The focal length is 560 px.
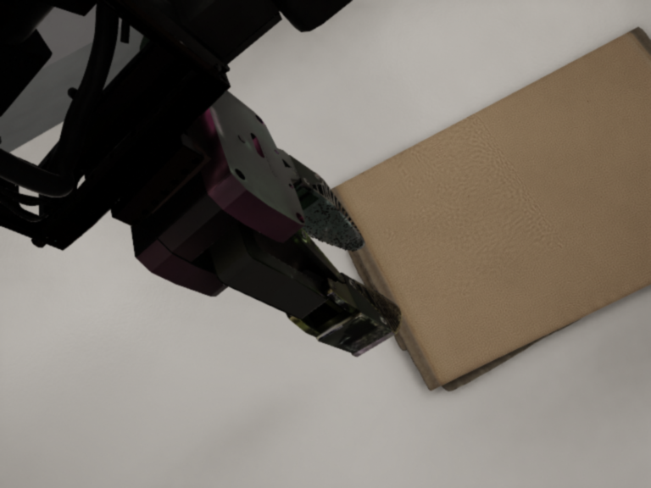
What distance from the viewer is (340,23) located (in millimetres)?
567

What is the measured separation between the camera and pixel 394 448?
1.547 feet

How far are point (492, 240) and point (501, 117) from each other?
12.0cm

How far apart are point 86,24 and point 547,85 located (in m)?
1.41

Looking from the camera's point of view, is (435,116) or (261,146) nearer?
(261,146)

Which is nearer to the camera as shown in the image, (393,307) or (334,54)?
(393,307)

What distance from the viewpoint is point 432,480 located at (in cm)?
46.3

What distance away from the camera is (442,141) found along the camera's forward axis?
52.0cm

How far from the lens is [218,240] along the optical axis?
0.23 metres

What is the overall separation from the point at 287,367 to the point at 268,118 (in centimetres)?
24.3

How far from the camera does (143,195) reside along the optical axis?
0.691 feet

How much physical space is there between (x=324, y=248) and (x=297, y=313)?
0.26 meters

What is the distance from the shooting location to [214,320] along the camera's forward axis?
514 millimetres

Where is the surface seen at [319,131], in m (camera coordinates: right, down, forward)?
(-0.006, -0.110, 0.543)

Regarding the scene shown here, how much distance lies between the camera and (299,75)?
559mm

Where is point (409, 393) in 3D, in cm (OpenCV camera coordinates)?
(7.3, 12.9, 48.0)

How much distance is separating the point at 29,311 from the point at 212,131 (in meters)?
0.41

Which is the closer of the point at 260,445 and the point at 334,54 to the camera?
the point at 260,445

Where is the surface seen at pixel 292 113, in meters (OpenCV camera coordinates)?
(-0.032, -0.129, 0.551)

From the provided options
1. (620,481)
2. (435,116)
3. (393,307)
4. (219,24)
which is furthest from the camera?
(435,116)

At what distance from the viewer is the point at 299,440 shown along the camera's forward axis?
482 mm

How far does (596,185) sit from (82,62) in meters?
1.43

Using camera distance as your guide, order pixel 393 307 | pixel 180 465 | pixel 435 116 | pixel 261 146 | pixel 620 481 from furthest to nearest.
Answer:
pixel 435 116
pixel 180 465
pixel 620 481
pixel 393 307
pixel 261 146
